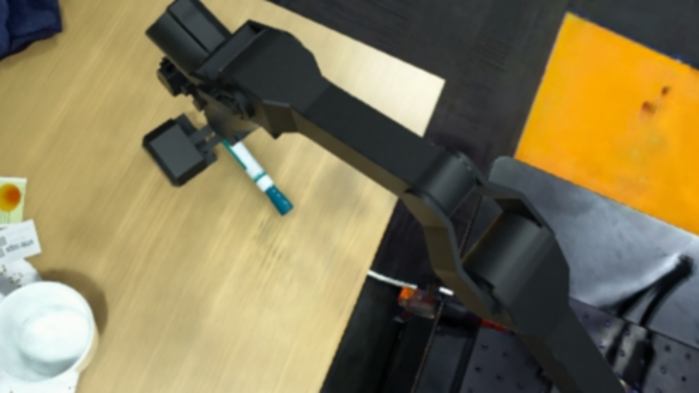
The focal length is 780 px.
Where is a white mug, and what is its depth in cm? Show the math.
Position in the image: (17, 342)
Endpoints: (35, 283), (35, 384)
Size in the image = 384 - 283 = 101 px
Real size ~ 9.3 cm
Distance from the camera = focal length * real size / size in the image = 780 * 9.3 / 101 = 71.8 cm
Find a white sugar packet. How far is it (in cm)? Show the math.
Position in the image: (0, 250)
Endpoints: (5, 228), (16, 260)
Size in the image = sqrt((16 - 5)**2 + (260 - 228)**2) = 34 px
Real size ~ 3.7 cm
Distance from the camera = focal length * real size / size in the image = 780 * 3.7 / 34 = 84.9 cm
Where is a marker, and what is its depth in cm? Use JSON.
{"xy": [265, 183], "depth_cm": 88.3}
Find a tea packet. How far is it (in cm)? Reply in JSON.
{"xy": [0, 204], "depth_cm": 84.3}
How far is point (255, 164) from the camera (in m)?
0.888
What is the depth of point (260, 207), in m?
0.891
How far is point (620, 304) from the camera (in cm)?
91.8
